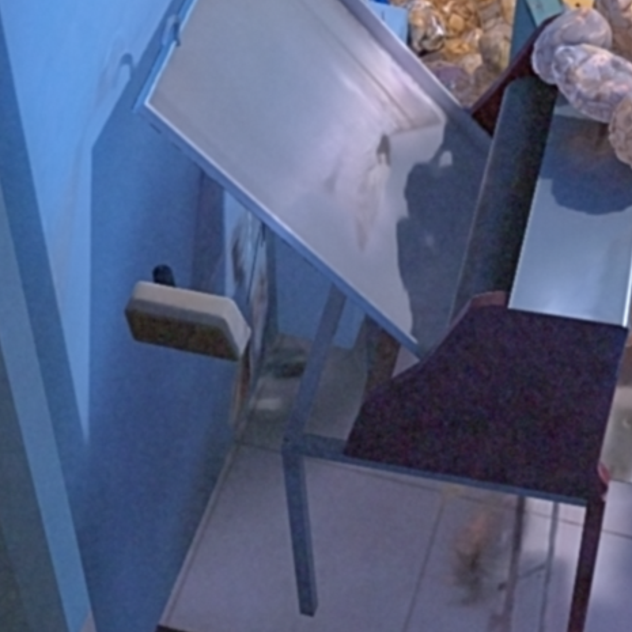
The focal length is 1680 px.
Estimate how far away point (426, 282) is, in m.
2.430
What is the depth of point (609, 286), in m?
2.160
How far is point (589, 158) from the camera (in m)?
2.298
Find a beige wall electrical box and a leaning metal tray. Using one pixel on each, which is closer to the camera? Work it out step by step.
Beige wall electrical box: at (148, 311), depth ≈ 198.6 cm
Leaning metal tray: at (385, 147), depth ≈ 244.8 cm
Depths: 198.6 < 244.8
Closer to the camera: beige wall electrical box
